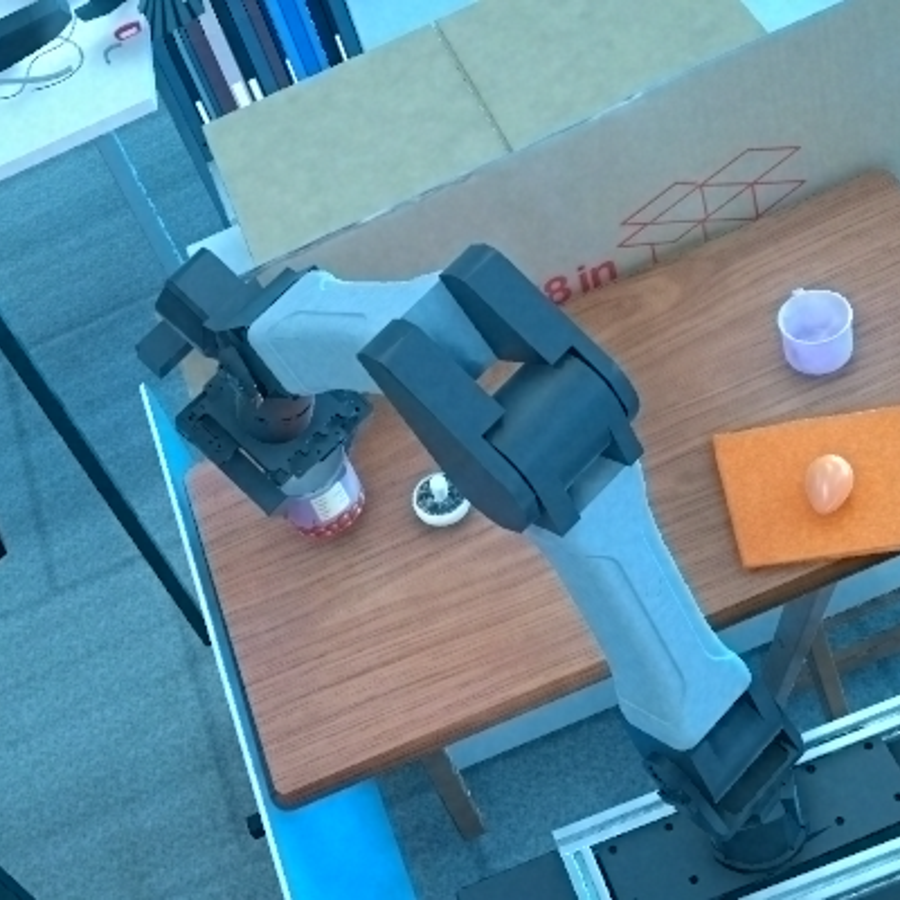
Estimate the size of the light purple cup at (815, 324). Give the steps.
Real size ≈ 6.3 cm
Endpoints: (815, 290), (815, 372)
Size in pixels = 372 - 290 = 82 px
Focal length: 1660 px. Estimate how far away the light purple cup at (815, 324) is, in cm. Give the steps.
Depth = focal length * real size / size in pixels = 1660 * 6.3 / 82 = 127.5 cm
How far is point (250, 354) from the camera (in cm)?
104.1
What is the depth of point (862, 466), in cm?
118.9
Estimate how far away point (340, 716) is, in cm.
121.2
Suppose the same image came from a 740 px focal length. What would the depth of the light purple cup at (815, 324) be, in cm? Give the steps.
Depth = focal length * real size / size in pixels = 740 * 6.3 / 82 = 56.9 cm
